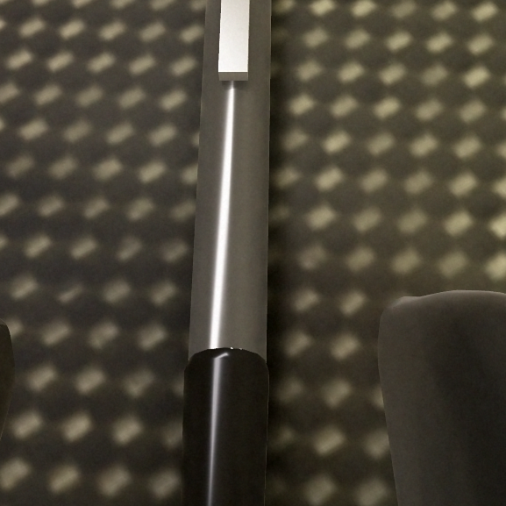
find the forward offset of point [340, 64] from the fingertips along the gripper's pointing direction
Give it in m.
0.060
Operator question: is point [340, 64] to the gripper's left in this view?
no
Point [100, 304]: how far in front of the fingers, along the direction the hand points, in m?
0.030
What's the horizontal offset of point [100, 304] from the tool tip in this view, in m?
0.016 to the left
How far does the TCP still need to travel forward to reach the level of point [225, 422], in m?
0.009
